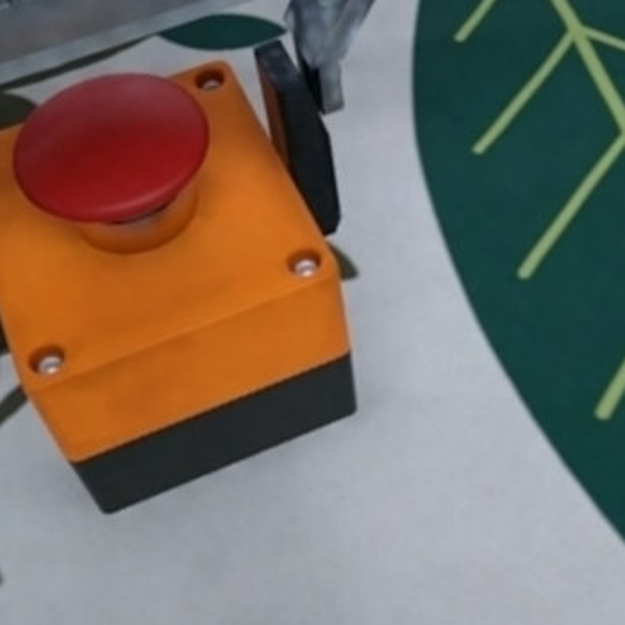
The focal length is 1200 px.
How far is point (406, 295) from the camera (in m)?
0.380
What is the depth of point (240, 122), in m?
0.295
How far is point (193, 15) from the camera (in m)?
0.225
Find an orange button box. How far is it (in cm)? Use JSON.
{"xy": [75, 209], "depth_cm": 25.0}
